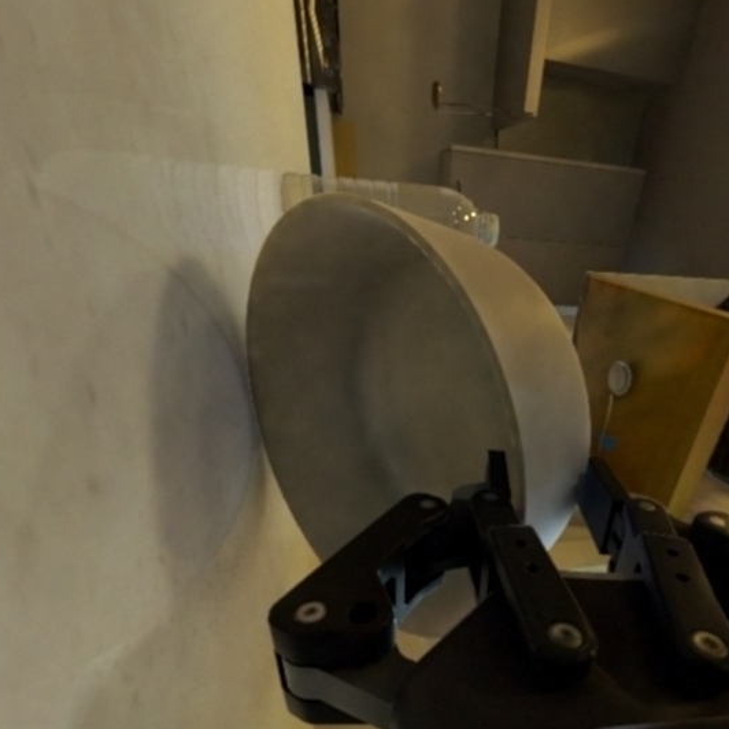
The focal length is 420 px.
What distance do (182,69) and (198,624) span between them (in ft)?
0.67

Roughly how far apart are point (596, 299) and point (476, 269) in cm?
75.4

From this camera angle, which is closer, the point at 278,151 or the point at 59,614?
the point at 59,614

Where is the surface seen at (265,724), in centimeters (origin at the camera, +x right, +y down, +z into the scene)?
(-4.9, 18.0, 18.3)

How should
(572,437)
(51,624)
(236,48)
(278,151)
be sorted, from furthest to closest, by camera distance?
(278,151), (236,48), (572,437), (51,624)

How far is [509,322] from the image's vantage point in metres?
0.12

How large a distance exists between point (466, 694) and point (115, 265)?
5.13 inches

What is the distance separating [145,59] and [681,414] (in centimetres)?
60.9

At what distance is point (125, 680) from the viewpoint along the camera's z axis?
0.10 meters

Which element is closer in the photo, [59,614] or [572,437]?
[59,614]

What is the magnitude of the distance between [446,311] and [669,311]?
0.53 meters

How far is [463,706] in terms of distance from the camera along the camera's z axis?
0.167 feet

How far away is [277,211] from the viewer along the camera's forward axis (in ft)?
1.36

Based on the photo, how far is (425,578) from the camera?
10.9 centimetres

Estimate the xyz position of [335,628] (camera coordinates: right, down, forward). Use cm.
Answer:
(-0.5, 4.8, 6.8)

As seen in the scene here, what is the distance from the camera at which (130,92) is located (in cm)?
16.5

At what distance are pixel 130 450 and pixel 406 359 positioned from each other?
0.14 meters

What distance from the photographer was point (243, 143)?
31.3cm

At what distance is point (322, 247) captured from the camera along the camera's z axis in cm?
20.5

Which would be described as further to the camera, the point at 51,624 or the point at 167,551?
the point at 167,551

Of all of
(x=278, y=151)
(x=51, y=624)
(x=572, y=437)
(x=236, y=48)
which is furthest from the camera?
(x=278, y=151)

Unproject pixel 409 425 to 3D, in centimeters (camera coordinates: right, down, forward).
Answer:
(3.1, 3.9, 24.3)

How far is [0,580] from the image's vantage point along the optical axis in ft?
0.25
